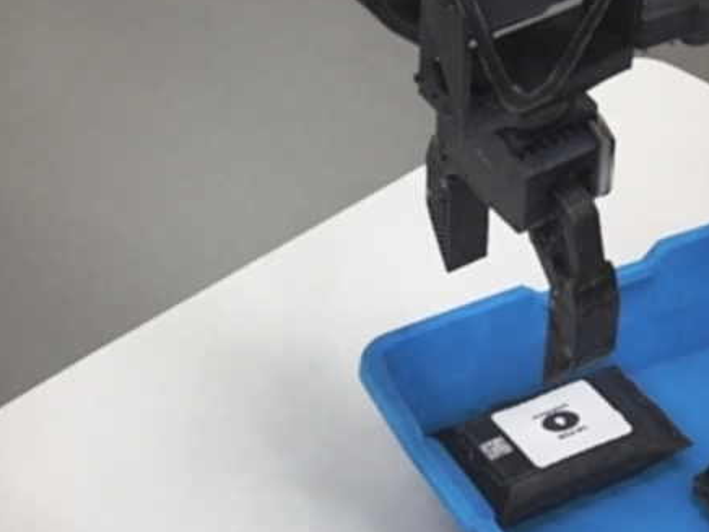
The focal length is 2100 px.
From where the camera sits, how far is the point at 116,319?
101.40 inches

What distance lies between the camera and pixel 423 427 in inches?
48.51

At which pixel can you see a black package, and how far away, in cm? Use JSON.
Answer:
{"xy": [558, 456], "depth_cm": 118.3}

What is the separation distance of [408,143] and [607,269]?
182.8 centimetres

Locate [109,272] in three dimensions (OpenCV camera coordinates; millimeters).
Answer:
(-308, 8, 2650)

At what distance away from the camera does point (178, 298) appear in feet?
8.531

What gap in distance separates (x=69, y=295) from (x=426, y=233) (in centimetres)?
127.6

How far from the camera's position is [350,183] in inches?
108.94

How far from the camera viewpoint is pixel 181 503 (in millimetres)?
1226

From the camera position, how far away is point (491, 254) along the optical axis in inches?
54.64

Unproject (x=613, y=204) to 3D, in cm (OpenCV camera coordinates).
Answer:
(17.5, -4.2, 142.2)

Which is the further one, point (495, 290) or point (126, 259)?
point (126, 259)

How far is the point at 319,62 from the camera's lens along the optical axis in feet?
9.846

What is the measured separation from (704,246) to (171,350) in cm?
34.0

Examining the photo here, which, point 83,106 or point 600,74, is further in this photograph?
point 83,106

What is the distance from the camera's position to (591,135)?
98.5 cm

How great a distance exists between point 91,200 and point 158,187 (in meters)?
0.089

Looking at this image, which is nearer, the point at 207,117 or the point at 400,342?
the point at 400,342
